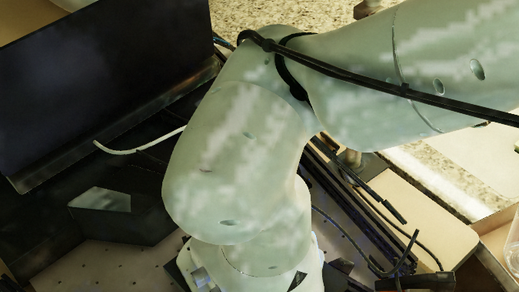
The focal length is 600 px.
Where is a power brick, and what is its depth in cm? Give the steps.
Location: (134, 216)
Endpoints: (107, 178), (149, 247)
Size in the image = sqrt((149 - 107)^2 + (247 - 178)^2) = 81 px
Real size: about 12.4 cm
Distance from the camera = focal length * real size / size in the image = 600 * 12.4 / 81 = 91.9 cm
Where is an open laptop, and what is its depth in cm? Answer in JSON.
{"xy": [72, 69], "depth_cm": 85.1}
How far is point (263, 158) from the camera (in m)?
0.507
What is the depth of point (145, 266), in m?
0.911
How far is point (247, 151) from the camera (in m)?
0.502
